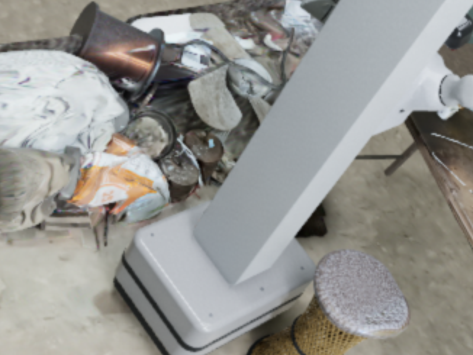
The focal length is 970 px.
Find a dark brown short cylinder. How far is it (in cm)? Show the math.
Location: (205, 151)
Edges: (194, 129), (216, 166)
Span in pixels = √((216 - 194)² + (166 - 129)²) = 43 px
Physical span ≈ 15.9 cm
Distance from the camera = focal length · physical span / span in pixels = 970 · 15.9 / 43 = 358.7 cm
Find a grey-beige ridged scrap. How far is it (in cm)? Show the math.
Location: (36, 174)
Edges: (32, 148), (35, 227)
Span in pixels = √((35 - 32)² + (227 - 148)²) = 79 px
Physical span ≈ 25.3 cm
Distance from the camera = focal length · physical span / span in pixels = 970 · 25.3 / 79 = 310.6 cm
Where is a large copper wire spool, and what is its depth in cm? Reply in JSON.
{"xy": [119, 48], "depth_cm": 323.0}
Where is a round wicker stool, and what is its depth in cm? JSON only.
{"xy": [346, 310], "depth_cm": 272.9}
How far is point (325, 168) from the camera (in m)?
2.542
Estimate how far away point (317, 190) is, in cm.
265.4
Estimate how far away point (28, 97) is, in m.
3.018
